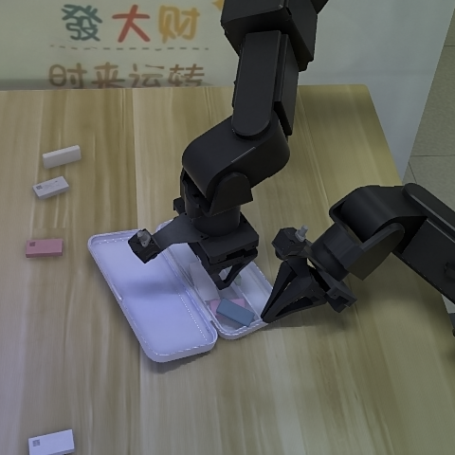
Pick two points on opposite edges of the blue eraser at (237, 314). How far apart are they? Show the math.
True span ~ 4.4 cm
Edge pixels: (219, 305), (251, 321)
Apparent span = sqrt((251 - 219)**2 + (321 - 305)**2) = 36 px
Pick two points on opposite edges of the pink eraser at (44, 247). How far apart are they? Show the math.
True span ~ 4.5 cm
Edge pixels: (25, 249), (62, 247)
Apparent span = sqrt((62 - 25)**2 + (249 - 247)**2) = 37 px
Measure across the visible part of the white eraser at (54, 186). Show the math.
True span ~ 4.5 cm
Edge pixels: (35, 193), (67, 182)
Apparent span = sqrt((67 - 35)**2 + (193 - 182)**2) = 34 px
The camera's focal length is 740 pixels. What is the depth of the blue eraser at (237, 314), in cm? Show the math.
Depth = focal length * true span / apparent span = 740 * 4.4 / 36 = 90.4 cm
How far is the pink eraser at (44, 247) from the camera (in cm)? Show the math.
Depth = focal length * true span / apparent span = 740 * 4.5 / 37 = 90.0 cm
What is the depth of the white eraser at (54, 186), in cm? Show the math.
Depth = focal length * true span / apparent span = 740 * 4.5 / 34 = 97.9 cm
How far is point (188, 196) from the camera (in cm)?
82.4
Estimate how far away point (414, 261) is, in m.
0.891
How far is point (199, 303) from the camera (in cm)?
90.8
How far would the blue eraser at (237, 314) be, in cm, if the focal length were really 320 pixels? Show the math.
Depth = focal length * true span / apparent span = 320 * 4.4 / 36 = 39.1 cm
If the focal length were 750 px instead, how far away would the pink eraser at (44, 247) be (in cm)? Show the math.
Depth = focal length * true span / apparent span = 750 * 4.5 / 37 = 91.2 cm
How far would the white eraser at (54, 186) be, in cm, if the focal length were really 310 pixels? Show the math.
Depth = focal length * true span / apparent span = 310 * 4.5 / 34 = 41.0 cm
